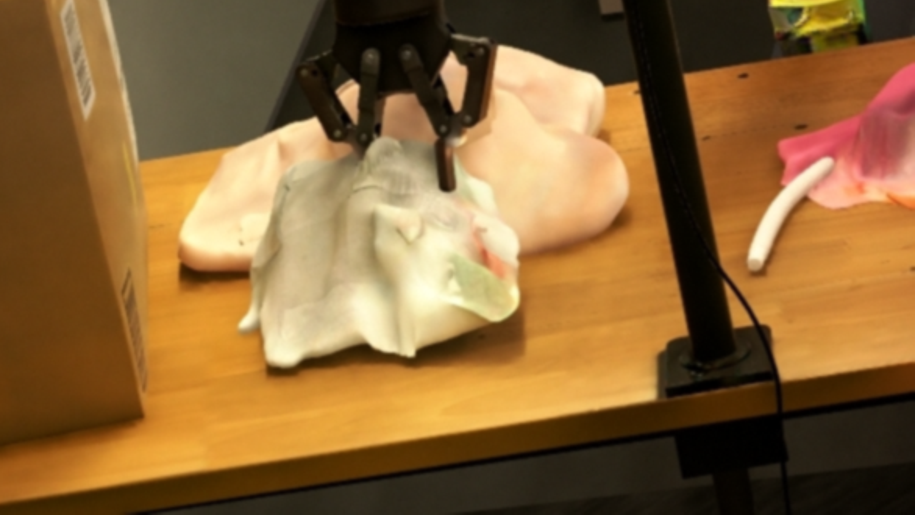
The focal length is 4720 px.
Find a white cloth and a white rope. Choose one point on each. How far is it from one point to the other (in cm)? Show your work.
White cloth: at (416, 269), depth ≈ 315.4 cm
White rope: at (792, 198), depth ≈ 327.6 cm
Difference in the image plane ≈ 26.8 cm
Depth difference = 327.6 - 315.4 = 12.2 cm
Straight-line distance = sqrt(difference in the image plane^2 + depth difference^2) = sqrt(26.8^2 + 12.2^2) = 29.4 cm
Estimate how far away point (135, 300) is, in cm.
318.1
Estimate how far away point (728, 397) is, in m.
3.022
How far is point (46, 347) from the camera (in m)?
3.141
